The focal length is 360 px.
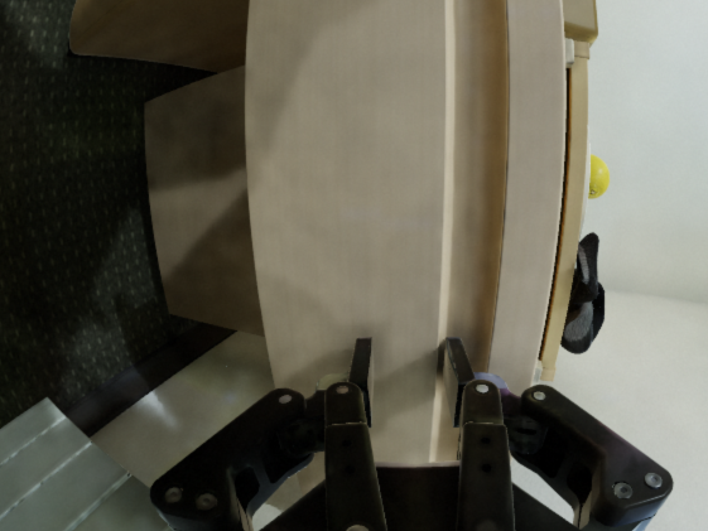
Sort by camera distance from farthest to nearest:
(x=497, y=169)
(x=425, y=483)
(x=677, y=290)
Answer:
(x=677, y=290) → (x=497, y=169) → (x=425, y=483)

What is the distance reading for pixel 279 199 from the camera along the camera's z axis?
158mm

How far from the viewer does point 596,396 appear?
0.453 metres

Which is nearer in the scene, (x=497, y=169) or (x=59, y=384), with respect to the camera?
(x=497, y=169)

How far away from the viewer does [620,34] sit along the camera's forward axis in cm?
69.5

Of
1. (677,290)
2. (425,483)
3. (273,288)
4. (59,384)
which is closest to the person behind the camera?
(425,483)

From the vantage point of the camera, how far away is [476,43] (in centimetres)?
11.5

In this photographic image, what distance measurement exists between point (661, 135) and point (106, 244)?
1.414 m

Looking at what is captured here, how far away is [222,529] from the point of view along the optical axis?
0.063 metres

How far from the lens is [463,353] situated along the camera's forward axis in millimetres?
132

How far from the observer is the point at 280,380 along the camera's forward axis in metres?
0.191

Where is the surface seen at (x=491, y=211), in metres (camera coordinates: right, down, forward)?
(0.053, -0.022, 0.130)

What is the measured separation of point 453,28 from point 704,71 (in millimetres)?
1249

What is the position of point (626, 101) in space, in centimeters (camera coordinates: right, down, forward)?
(78.0, -51.6, 75.3)

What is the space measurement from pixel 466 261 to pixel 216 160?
0.425m

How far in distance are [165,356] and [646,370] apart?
3.140 feet

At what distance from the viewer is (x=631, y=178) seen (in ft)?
2.656

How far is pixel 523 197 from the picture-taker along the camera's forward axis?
0.114 m

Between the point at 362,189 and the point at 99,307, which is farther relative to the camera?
the point at 99,307

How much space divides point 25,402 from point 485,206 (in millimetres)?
684

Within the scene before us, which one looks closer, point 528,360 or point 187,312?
point 528,360

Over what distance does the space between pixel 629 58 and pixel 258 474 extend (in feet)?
4.098

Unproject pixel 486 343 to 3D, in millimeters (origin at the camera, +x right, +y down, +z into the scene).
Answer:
(57, 33, 142)
